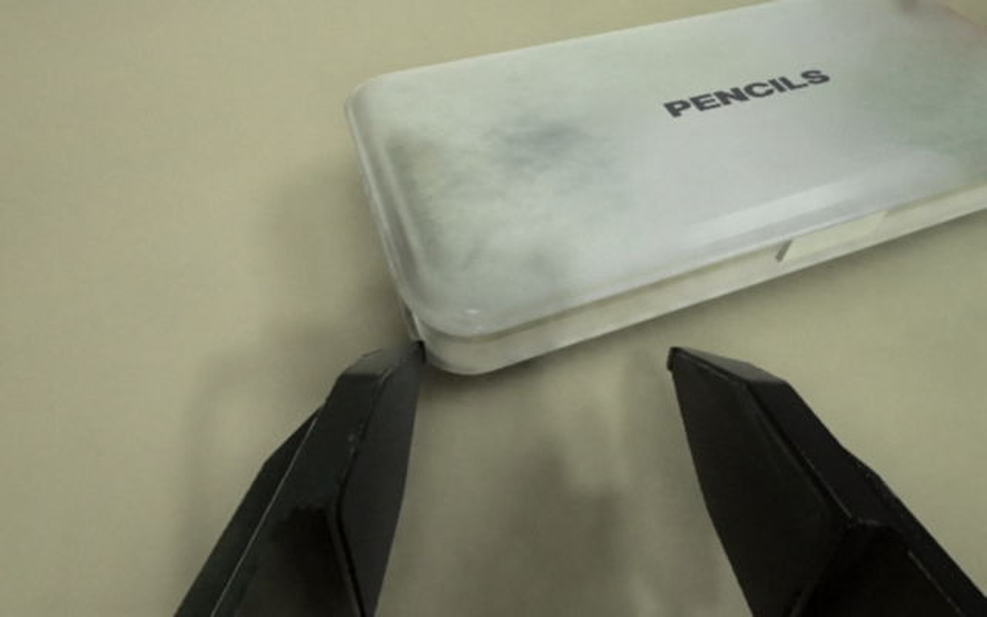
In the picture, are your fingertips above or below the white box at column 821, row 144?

The fingertips appear below the white box at column 821, row 144 in the picture.

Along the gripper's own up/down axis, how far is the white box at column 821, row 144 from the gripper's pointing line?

4.0cm up relative to the gripper axis.

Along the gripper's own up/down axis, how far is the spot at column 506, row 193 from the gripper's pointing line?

3.2cm up relative to the gripper axis.

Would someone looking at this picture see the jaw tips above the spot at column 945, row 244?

No.

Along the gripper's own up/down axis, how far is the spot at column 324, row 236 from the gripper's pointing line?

1.1cm up relative to the gripper axis.

